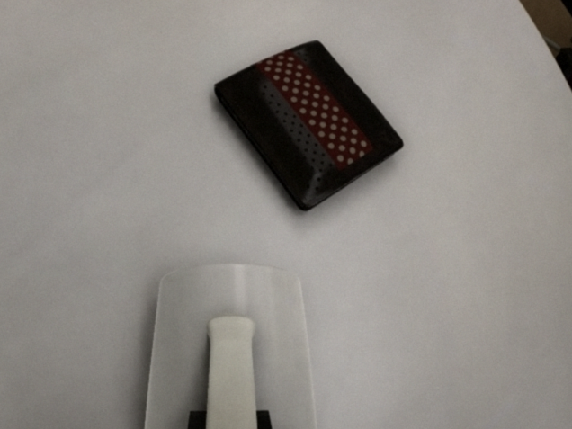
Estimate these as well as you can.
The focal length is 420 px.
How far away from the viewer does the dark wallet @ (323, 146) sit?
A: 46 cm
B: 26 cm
B
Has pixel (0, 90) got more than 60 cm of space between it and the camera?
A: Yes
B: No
B
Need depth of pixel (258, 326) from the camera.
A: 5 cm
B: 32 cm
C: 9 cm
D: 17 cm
D
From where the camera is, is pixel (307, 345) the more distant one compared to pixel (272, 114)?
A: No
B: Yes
A
